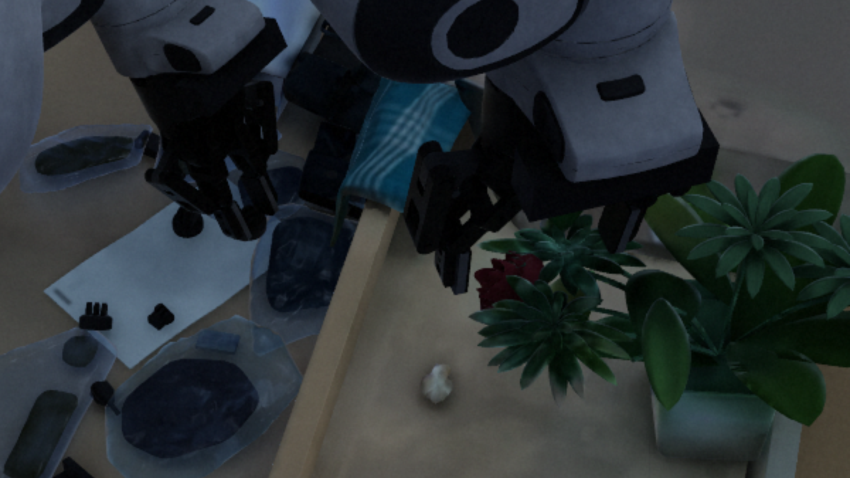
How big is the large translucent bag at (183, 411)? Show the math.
True size ≈ 16.6 cm
Edge pixels: (113, 465), (283, 337)
Apparent size = √((283 - 113)² + (465 - 337)²) = 213 px
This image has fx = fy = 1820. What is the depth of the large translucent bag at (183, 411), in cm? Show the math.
Depth = focal length × true size / apparent size = 1820 × 16.6 / 213 = 141.8 cm
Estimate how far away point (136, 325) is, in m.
1.498
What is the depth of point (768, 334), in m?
1.064
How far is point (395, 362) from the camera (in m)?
1.171
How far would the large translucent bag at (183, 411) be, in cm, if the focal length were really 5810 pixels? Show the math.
Depth = focal length × true size / apparent size = 5810 × 16.6 / 213 = 452.8 cm
